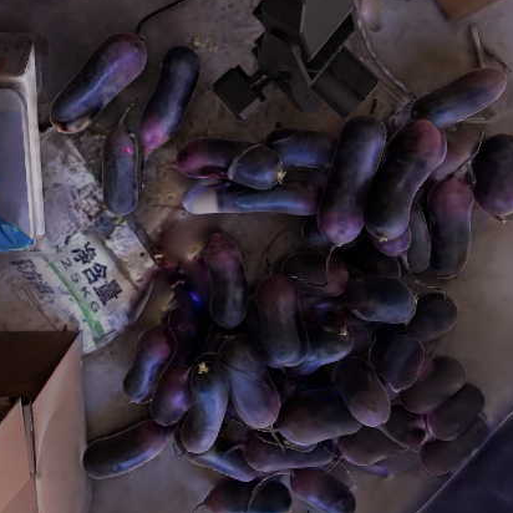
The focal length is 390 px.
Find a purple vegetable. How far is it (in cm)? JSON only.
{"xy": [341, 209], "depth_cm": 56.2}
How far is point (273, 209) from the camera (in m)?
0.613
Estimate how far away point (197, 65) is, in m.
0.577
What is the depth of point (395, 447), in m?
0.663
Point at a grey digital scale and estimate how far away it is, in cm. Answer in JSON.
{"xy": [4, 141], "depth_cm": 52.9}
